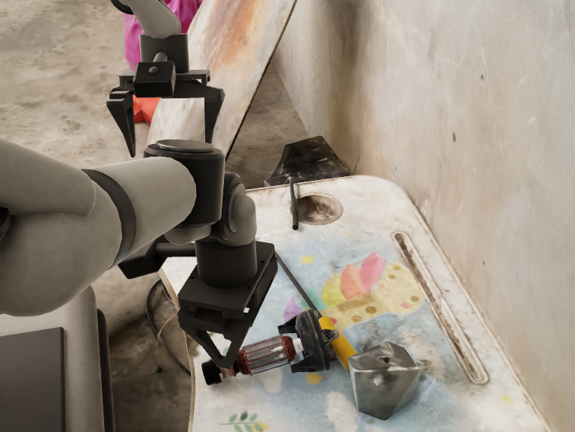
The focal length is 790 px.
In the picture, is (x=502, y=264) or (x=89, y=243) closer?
(x=89, y=243)

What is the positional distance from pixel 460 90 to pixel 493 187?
0.442 feet

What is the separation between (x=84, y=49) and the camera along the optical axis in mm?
2152

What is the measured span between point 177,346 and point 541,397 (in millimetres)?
610

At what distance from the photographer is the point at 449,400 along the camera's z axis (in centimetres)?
87.7

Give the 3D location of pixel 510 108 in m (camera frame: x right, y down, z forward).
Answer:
(0.242, -0.116, 0.852)

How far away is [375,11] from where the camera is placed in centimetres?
124.3

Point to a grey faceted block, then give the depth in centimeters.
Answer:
(391, 382), 83.6 centimeters

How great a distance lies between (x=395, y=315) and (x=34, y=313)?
643mm

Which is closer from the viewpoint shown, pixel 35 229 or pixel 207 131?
pixel 35 229

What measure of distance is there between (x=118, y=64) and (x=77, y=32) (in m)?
0.250

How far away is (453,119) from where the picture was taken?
39.59 inches

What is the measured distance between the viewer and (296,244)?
1.094 m

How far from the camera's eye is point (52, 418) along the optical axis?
0.903 meters

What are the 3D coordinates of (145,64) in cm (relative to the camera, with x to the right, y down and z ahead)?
(-15.6, -16.6, 86.6)

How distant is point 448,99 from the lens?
3.316ft

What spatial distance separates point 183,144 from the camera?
0.612 m

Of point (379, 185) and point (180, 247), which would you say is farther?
point (379, 185)
